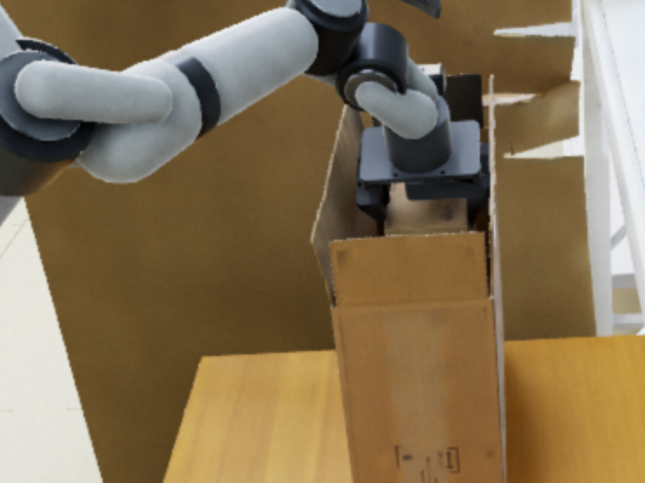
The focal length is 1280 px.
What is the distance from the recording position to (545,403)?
134.6 cm

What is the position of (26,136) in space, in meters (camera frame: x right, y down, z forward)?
(-0.183, -0.065, 0.787)

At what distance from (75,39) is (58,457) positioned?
892 millimetres

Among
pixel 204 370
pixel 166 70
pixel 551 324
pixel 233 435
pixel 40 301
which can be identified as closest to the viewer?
pixel 166 70

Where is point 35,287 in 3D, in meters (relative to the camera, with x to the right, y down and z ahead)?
(-0.651, 0.105, 2.893)

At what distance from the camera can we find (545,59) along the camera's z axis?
165.4cm

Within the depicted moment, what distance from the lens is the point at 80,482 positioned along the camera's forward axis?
2.23m

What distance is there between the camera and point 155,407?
6.640ft

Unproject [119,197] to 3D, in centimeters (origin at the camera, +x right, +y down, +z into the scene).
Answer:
(-29.2, -6.4, 183.0)

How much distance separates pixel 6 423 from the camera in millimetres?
2422

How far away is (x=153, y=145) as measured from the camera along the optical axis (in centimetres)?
84.8

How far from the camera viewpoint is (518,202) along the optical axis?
175.0 centimetres

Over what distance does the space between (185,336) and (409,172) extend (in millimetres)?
918

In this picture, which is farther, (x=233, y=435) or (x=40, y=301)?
(x=40, y=301)

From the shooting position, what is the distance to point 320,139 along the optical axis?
1747mm

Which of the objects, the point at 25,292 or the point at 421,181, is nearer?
the point at 421,181

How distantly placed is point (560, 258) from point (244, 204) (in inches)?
17.59

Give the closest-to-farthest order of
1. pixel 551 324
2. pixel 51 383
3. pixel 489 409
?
1. pixel 489 409
2. pixel 551 324
3. pixel 51 383

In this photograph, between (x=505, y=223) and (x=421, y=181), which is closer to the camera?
(x=421, y=181)

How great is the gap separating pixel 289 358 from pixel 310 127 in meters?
0.39

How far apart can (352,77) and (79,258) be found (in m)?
0.97

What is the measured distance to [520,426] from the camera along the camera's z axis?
131.7 cm

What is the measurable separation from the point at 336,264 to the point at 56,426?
1502mm
